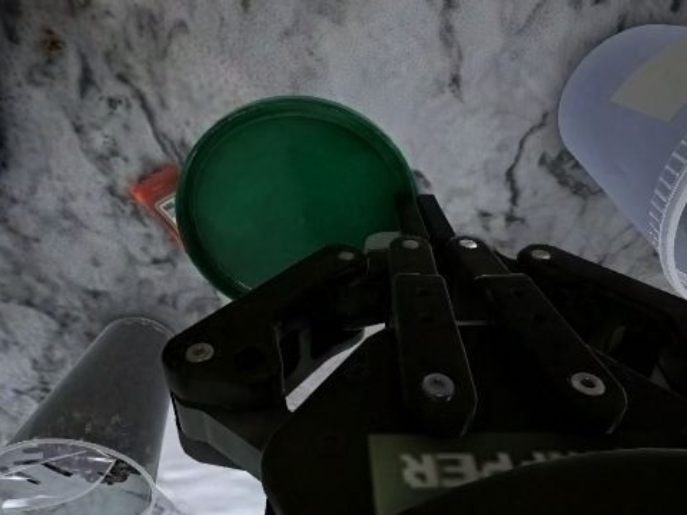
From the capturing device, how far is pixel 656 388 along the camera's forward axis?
0.09 meters

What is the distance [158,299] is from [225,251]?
206 mm

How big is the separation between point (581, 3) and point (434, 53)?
82 millimetres

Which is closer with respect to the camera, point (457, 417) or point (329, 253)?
point (457, 417)

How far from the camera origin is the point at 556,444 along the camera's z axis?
75 millimetres

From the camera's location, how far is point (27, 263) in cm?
33.5

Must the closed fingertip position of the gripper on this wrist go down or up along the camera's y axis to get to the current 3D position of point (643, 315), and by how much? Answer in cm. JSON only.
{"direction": "down", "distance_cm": 2.7}

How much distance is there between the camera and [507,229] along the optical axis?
33.3cm

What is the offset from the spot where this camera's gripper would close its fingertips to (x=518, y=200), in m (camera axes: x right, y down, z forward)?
(0.096, -0.025, 0.147)

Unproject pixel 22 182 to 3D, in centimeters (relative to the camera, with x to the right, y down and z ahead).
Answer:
(-20.5, -4.8, 30.1)

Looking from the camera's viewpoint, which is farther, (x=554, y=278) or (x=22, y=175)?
(x=22, y=175)

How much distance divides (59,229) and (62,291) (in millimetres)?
55

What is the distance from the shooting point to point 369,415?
80mm

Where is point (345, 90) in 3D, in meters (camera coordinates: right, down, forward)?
(0.001, -0.098, 0.276)

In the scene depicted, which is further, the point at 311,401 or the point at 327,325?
the point at 327,325

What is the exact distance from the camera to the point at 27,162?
29.4 cm

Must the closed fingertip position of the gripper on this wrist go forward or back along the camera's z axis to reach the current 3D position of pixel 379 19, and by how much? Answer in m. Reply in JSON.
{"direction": "forward", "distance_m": 0.082}

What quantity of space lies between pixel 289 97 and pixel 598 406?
4.71 inches

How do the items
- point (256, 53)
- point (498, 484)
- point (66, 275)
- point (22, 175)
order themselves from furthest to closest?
point (66, 275)
point (22, 175)
point (256, 53)
point (498, 484)

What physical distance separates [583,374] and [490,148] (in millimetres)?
242

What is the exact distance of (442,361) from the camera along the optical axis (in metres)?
0.08

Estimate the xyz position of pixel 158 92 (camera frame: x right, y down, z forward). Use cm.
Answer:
(-10.8, -9.6, 27.3)

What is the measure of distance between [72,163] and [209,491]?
367mm

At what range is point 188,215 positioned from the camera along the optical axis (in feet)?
0.56

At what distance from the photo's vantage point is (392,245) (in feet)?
0.42

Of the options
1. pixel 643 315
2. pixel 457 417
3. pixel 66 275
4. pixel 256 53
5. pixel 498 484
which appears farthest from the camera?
pixel 66 275

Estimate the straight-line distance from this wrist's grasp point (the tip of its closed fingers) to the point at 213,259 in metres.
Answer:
0.08
